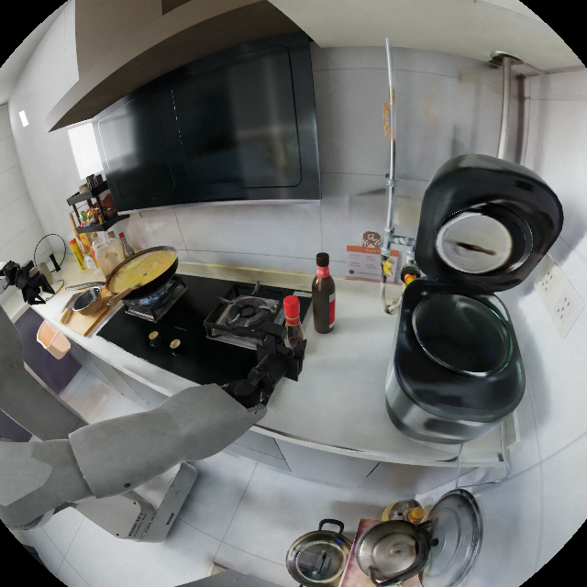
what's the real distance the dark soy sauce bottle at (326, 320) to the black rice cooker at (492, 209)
approximately 50.6 centimetres
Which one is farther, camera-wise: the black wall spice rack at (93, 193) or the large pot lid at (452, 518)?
the black wall spice rack
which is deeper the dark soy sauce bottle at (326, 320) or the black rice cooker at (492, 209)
the dark soy sauce bottle
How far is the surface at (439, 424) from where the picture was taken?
approximately 33.7 centimetres
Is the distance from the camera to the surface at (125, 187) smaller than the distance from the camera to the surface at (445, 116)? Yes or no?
no
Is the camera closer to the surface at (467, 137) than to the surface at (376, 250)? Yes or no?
yes
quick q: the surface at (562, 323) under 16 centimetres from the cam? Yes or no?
no
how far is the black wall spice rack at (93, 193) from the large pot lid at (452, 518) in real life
approximately 172.3 centimetres
